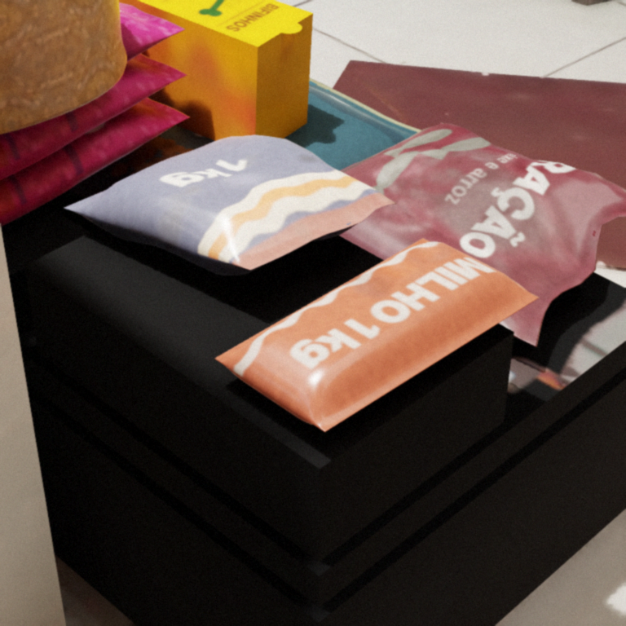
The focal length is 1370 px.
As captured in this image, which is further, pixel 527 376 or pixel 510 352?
pixel 527 376

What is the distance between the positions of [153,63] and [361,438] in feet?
1.816

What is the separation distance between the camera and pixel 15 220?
4.312 ft

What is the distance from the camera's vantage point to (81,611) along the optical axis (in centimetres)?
128.4

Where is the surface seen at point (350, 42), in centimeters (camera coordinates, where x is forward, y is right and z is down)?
(223.3, 6.1, -44.2)

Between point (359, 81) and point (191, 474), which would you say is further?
point (359, 81)

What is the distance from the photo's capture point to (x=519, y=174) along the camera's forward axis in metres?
1.318

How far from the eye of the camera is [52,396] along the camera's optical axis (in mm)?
1205

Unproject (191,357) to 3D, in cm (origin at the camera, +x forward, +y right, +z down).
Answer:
(105.6, -9.4, 3.4)

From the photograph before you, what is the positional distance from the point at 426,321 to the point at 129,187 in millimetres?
292

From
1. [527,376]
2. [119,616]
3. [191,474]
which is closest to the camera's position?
[191,474]

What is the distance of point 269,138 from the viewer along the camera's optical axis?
118.2cm

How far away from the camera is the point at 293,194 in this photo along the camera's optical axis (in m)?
1.116

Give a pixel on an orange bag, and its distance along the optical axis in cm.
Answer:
(349, 330), 100.2 cm

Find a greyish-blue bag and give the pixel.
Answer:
(297, 195)

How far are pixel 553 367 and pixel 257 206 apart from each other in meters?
0.304

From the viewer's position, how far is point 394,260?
1074mm

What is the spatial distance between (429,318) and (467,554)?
24.5 cm

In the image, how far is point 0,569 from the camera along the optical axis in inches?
45.46
